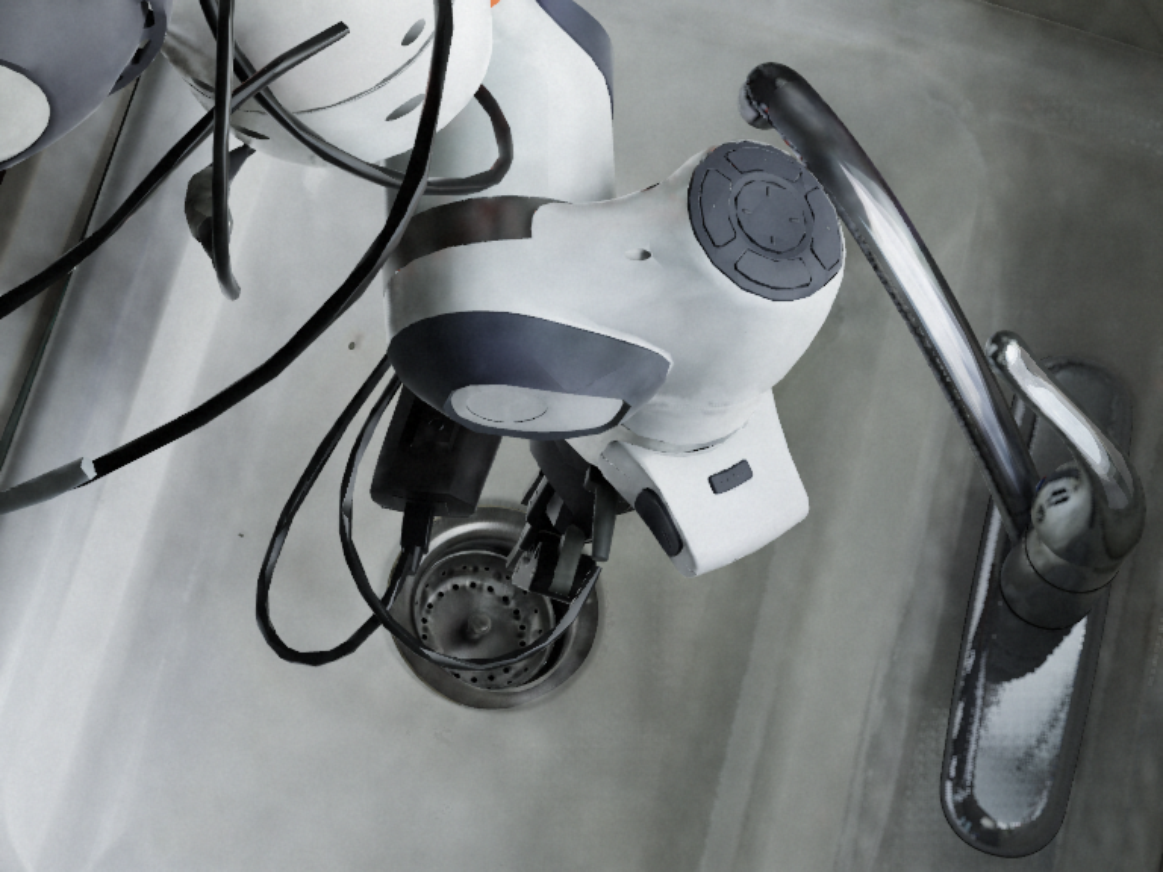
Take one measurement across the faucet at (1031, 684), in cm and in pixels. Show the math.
True span ≈ 6.3 cm
Edges: (957, 667), (1090, 698)
Span in the image = √((1090 - 957)² + (698 - 667)²) = 137 px
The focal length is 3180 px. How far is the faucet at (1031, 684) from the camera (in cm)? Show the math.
Depth = focal length · true span / span in the image = 3180 · 6.3 / 137 = 146.2 cm
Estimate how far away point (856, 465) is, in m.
1.664
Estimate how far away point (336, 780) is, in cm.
160.4
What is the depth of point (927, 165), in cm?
163.5
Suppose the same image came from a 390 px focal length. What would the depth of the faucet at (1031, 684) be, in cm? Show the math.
Depth = focal length · true span / span in the image = 390 · 6.3 / 137 = 17.9 cm
